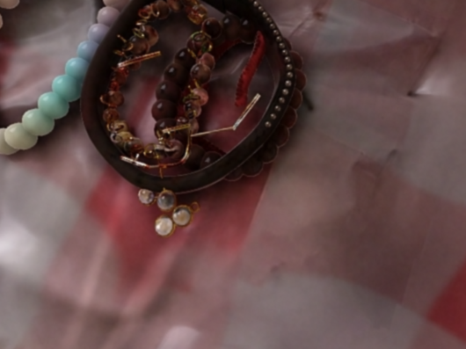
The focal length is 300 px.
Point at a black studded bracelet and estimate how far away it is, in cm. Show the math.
Location: (100, 63)
Opposite edges: (114, 169), (257, 0)
Size in pixels = √((257 - 114)² + (169 - 0)²) = 221 px
Real size ≈ 7.6 cm
Distance = focal length · real size / size in pixels = 300 · 7.6 / 221 = 10.3 cm
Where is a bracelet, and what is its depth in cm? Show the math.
Location: (136, 44)
Opposite edges: (103, 119), (211, 46)
Size in pixels = √((211 - 103)² + (119 - 46)²) = 130 px
Real size ≈ 4.5 cm
Distance = focal length · real size / size in pixels = 300 · 4.5 / 130 = 10.4 cm
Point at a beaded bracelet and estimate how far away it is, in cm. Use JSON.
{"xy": [69, 87], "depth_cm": 10.2}
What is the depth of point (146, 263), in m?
0.103
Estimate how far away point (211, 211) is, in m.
0.107
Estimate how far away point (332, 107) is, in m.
0.113
